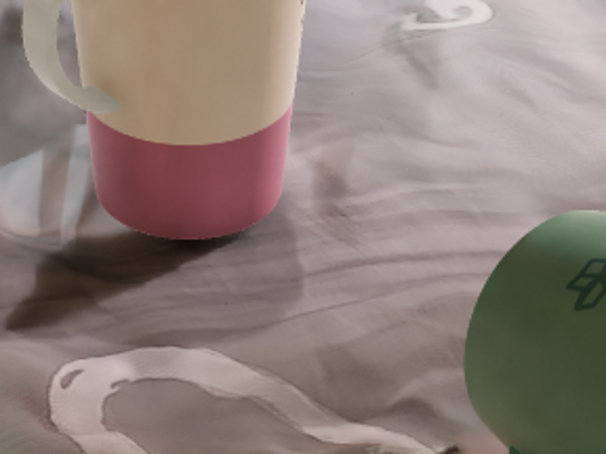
Q1. camera to the surface at 175,59 distance pls
Give it in cm. Number only.
A1. 94

Q2. More than 200 cm between the camera and the surface at 474,402?
A2. No

Q3. i need the depth for the surface at 266,80
Give it in cm. Number only.
A3. 96

Q4. What's the z-distance of the surface at 287,49 from the camera? Give it in cm. Number only.
A4. 96

Q5. Say the depth of the surface at 592,263. Give it in cm. Number only.
A5. 86

Q6. I want to know how far the surface at 541,425 is from the camera. Give it in cm. Number only.
A6. 85

Q7. Can you tell how far the surface at 41,59 is from the camera? Give it in cm. Number only.
A7. 94

